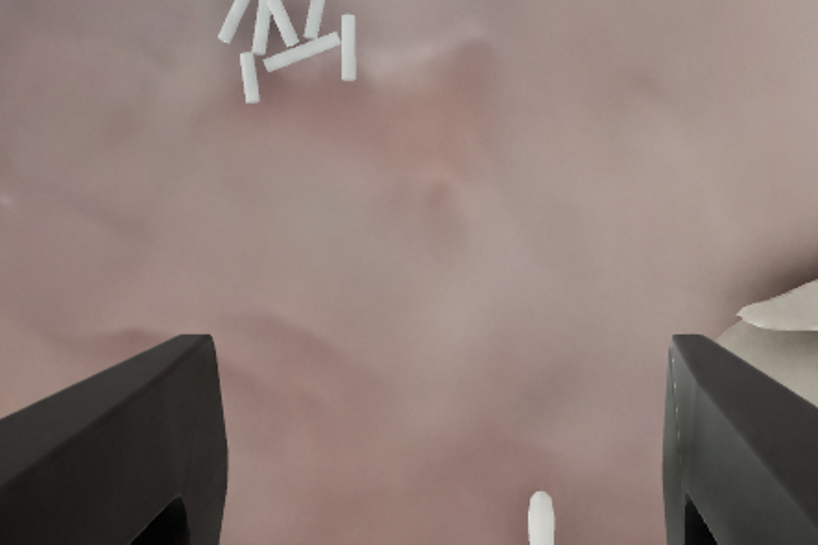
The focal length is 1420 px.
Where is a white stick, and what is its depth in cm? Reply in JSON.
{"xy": [541, 532], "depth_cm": 22.7}
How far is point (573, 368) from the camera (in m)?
0.233
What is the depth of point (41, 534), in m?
0.077
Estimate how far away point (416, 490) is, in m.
0.231
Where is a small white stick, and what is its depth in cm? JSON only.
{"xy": [294, 58], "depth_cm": 23.4}
